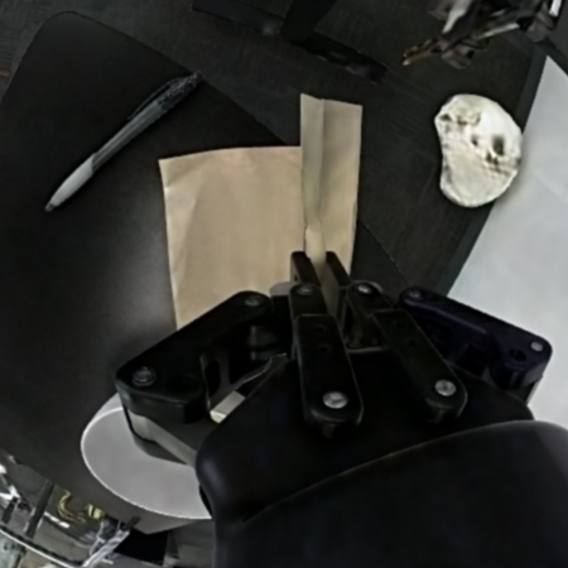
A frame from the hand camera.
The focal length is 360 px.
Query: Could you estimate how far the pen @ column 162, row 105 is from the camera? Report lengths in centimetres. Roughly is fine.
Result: 20 centimetres
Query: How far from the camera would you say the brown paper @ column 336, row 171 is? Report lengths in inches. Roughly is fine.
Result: 9 inches
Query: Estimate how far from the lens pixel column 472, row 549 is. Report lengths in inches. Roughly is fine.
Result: 1 inch
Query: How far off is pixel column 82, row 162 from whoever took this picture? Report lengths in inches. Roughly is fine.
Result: 8 inches
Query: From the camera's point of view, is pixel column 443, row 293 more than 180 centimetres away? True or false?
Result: false
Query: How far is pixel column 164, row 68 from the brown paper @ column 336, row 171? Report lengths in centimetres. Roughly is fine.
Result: 13 centimetres
